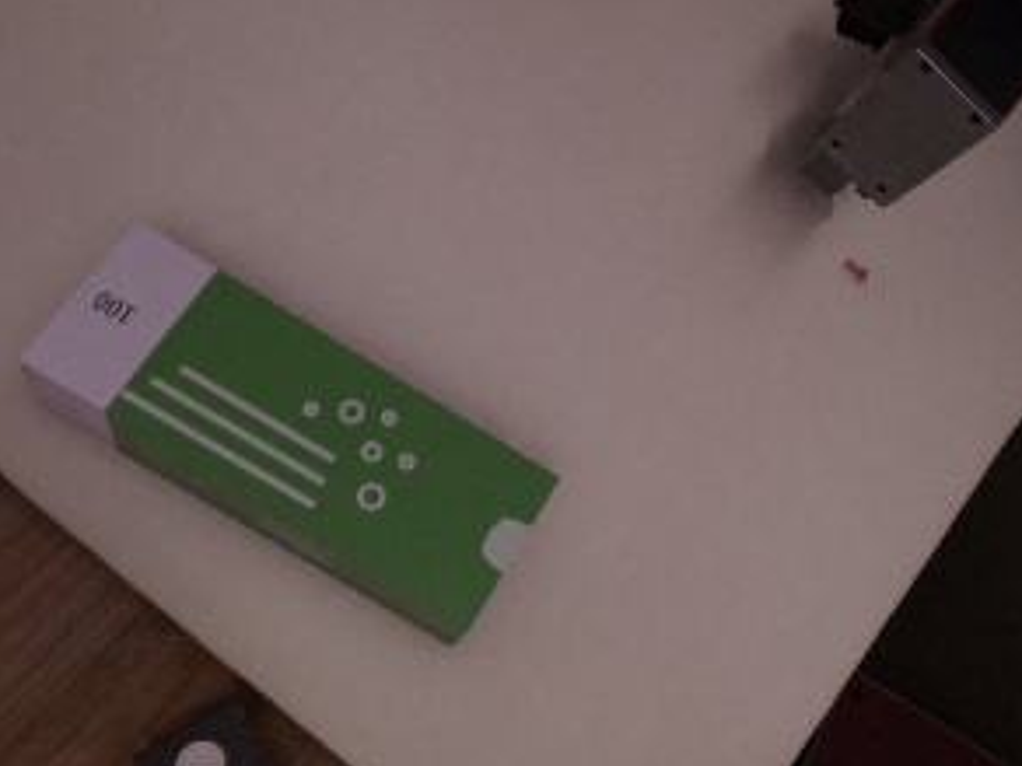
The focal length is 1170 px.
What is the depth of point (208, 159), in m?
0.550
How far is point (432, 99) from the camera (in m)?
0.591
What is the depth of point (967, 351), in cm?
64.3
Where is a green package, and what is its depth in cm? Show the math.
Pixel: (257, 428)
Endpoints: (70, 301), (507, 563)
Apparent span = sqrt((507 - 70)^2 + (563 - 301)^2) = 510 px
Actual span: about 20.2 cm
Depth = focal length * actual span / apparent span = 1170 * 20.2 / 510 = 46.3 cm
